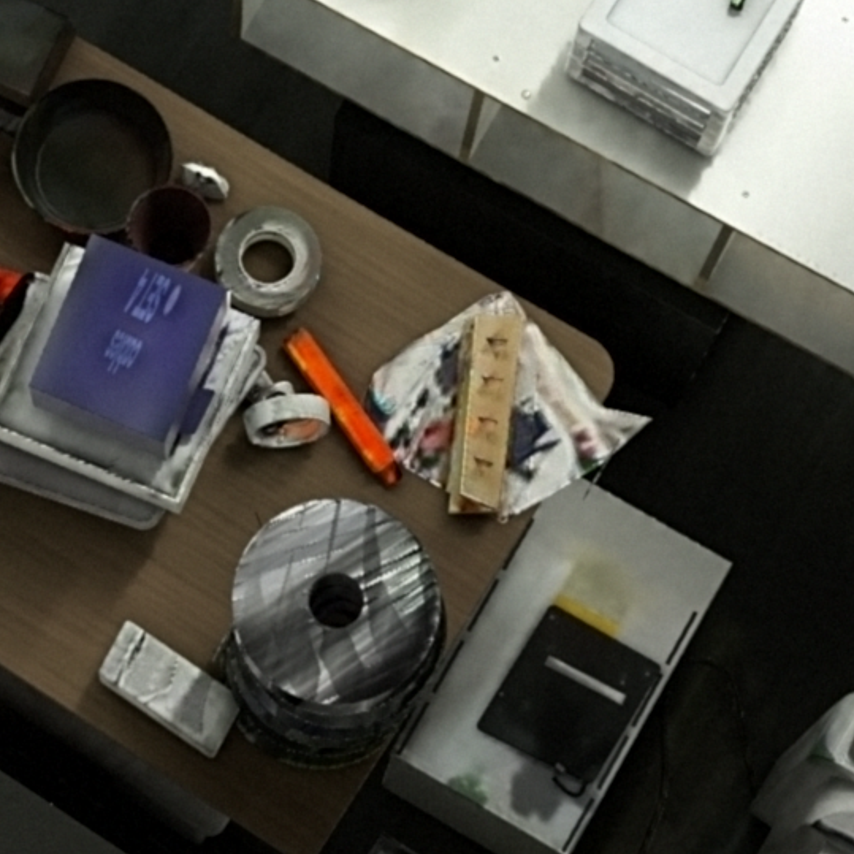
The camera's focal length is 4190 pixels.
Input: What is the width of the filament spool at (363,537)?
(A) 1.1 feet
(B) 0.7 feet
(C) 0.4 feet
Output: (B)
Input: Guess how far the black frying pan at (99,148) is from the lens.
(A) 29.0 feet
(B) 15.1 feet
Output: (B)
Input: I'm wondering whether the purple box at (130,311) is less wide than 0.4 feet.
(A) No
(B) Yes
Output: (A)
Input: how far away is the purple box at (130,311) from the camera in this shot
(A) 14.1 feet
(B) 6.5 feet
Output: (A)
